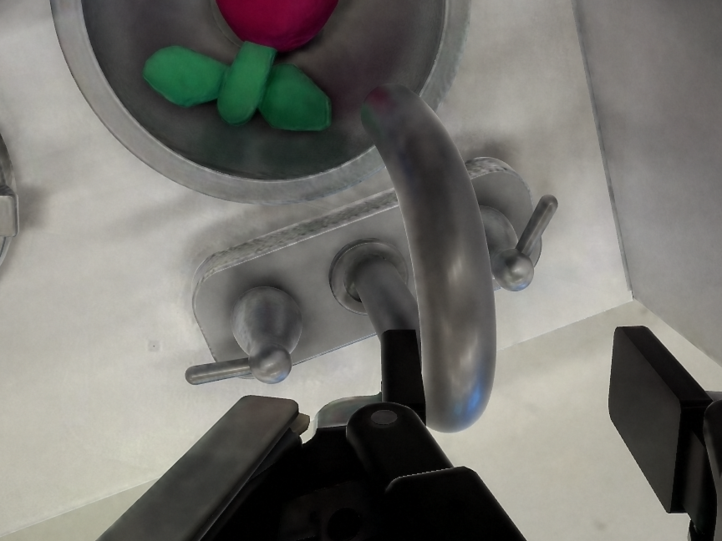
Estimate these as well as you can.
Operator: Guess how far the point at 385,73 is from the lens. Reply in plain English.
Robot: The image puts the point at 385,73 at a depth of 14.0 inches.
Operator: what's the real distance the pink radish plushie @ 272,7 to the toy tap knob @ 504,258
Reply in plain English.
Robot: Between the pink radish plushie @ 272,7 and the toy tap knob @ 504,258, the distance is 5.5 inches.
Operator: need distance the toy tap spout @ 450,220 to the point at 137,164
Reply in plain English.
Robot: The vector from the toy tap spout @ 450,220 to the point at 137,164 has a length of 7.1 inches.
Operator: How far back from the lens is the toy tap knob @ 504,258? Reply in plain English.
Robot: From where the picture was taken, the toy tap knob @ 504,258 is about 11.5 inches away.
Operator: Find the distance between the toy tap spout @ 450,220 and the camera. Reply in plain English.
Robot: The toy tap spout @ 450,220 lies at roughly 7.2 inches from the camera.
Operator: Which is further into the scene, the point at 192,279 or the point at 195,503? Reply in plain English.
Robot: Of the point at 192,279 and the point at 195,503, the more distant from the viewpoint is the point at 192,279.
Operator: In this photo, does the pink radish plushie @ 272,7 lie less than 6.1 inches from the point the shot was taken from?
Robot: No.
